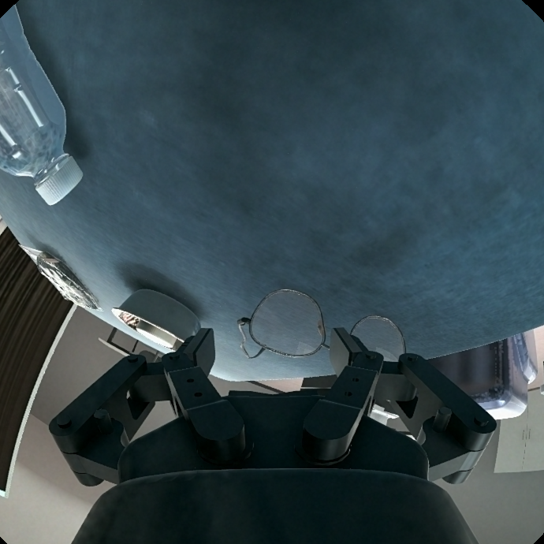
The round metal frame glasses at <279, 326> appears at a camera distance of 17.2cm.
Between the surface at <255, 303> and the clear plastic bag at <76, 295>, the one that comes first in depth is the surface at <255, 303>.
The depth of the surface at <383, 279> exceeds that of the surface at <202, 178> by 2.3cm.
Between the surface at <303, 75> and the surface at <132, 327>, the lens is nearest to the surface at <303, 75>.
